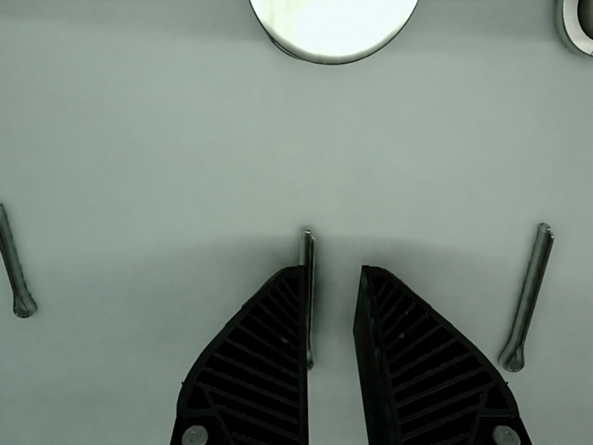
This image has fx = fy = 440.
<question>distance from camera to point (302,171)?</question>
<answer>12.3 cm</answer>
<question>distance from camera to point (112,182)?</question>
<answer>12.4 cm</answer>
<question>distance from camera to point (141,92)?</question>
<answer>11.4 cm</answer>
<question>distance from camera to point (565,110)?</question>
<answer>11.6 cm</answer>
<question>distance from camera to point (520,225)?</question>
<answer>12.9 cm</answer>
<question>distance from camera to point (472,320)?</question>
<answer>14.3 cm</answer>
